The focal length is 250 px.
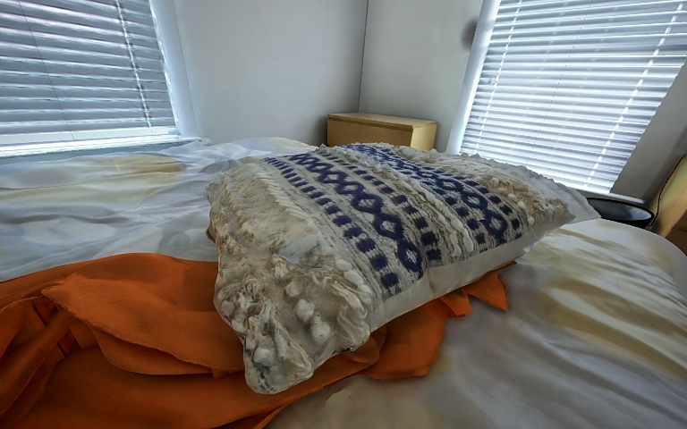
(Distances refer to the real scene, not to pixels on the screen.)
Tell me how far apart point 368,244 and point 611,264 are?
0.46 metres

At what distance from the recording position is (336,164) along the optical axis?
0.40 metres

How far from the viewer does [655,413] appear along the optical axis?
0.23m

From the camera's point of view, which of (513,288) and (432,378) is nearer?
(432,378)

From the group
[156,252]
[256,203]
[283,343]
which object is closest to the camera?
[283,343]

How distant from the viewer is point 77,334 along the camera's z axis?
20.9 centimetres

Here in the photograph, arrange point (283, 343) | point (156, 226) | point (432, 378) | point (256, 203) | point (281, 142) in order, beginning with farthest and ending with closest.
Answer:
point (281, 142)
point (156, 226)
point (256, 203)
point (432, 378)
point (283, 343)

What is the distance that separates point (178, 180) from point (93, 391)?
26.98 inches

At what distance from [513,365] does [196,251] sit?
483 millimetres

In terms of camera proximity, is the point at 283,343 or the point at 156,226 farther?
the point at 156,226

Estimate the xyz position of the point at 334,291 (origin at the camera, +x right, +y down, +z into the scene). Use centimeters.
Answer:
(-0.8, 6.3, 20.3)

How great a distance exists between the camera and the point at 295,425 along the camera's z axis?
206mm

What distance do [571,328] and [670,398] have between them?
0.09m

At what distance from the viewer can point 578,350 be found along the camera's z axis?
11.46 inches

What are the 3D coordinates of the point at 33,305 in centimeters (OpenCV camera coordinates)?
(-23.4, 6.8, 18.9)

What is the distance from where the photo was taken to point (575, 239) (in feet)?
1.57

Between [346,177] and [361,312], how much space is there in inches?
7.97

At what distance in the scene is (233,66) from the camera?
61.25 inches

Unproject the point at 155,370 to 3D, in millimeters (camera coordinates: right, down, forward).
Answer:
(-144, 119, 192)

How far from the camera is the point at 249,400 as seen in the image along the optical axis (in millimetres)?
197

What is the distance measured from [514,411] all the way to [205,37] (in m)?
1.90

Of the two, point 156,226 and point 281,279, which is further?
point 156,226

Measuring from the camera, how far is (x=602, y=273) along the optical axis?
393mm
